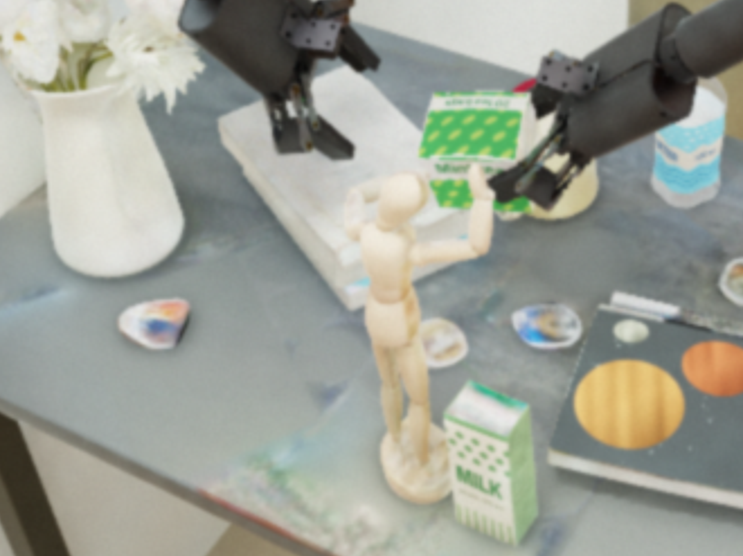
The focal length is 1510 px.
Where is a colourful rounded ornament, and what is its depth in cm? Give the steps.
Location: (151, 334)
Edge pixels: (119, 325), (186, 325)
Span in pixels = 186 − 119 = 67 px
Actual span ≈ 5.9 cm
Depth = focal length × actual span ÷ span in pixels = 1510 × 5.9 ÷ 67 = 133.0 cm
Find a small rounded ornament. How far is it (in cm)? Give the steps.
Location: (564, 329)
Edge pixels: (516, 326), (580, 326)
Span in pixels = 580 − 516 = 64 px
Actual span ≈ 5.7 cm
Depth = focal length × actual span ÷ span in pixels = 1510 × 5.7 ÷ 64 = 134.5 cm
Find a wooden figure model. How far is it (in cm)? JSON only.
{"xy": [397, 246], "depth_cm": 102.3}
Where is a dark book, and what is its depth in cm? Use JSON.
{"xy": [665, 437], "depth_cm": 117.4}
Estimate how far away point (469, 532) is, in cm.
117.2
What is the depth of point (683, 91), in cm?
109.3
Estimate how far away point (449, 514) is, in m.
1.185
